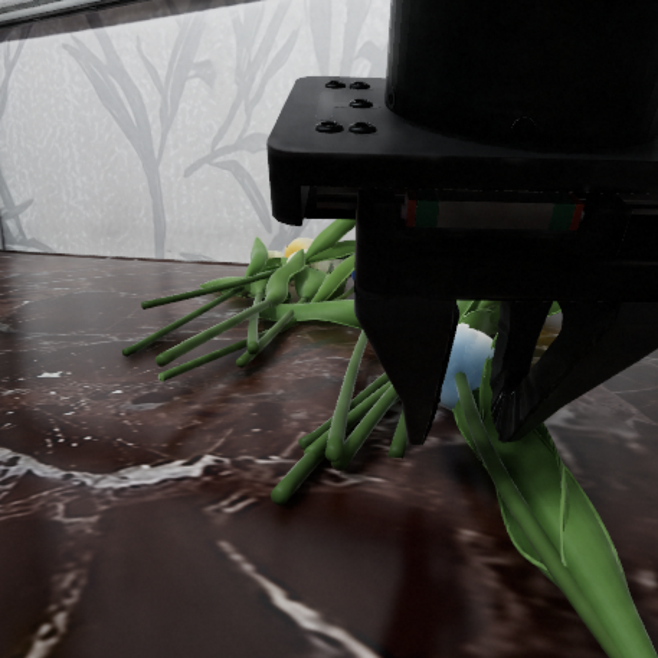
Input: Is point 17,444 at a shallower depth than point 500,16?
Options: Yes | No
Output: No
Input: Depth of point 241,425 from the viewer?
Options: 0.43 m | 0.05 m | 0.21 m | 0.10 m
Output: 0.21 m
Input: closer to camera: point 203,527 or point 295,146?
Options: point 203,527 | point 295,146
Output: point 295,146
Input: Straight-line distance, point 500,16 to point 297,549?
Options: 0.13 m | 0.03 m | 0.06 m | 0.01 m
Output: 0.13 m
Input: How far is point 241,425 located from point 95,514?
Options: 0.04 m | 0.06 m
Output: 0.06 m
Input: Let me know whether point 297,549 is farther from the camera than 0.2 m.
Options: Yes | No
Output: No
